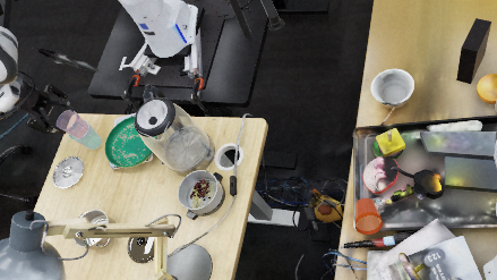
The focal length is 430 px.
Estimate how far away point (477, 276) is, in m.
1.05
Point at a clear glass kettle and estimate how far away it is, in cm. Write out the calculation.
Location: (191, 152)
Edge pixels: (151, 151), (188, 114)
Size in the image = sqrt((188 - 151)**2 + (151 - 114)**2) = 52 px
True size ~ 14.5 cm
Depth = focal length * true size / size in the image = 430 * 14.5 / 52 = 119.9 cm
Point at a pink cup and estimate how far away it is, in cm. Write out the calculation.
Location: (68, 117)
Edge pixels: (60, 114), (85, 133)
Size in the image = sqrt((85 - 60)**2 + (133 - 114)**2) = 31 px
True size ~ 9.5 cm
Depth = focal length * true size / size in the image = 430 * 9.5 / 31 = 131.8 cm
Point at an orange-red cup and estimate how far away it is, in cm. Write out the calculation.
Location: (363, 220)
Edge pixels: (368, 198), (368, 234)
Size in the image = 234 - 198 = 36 px
True size ~ 10.0 cm
Depth = focal length * true size / size in the image = 430 * 10.0 / 36 = 119.4 cm
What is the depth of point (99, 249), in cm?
129.1
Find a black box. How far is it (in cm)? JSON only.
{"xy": [478, 35], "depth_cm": 120.3}
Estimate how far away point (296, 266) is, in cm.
197.6
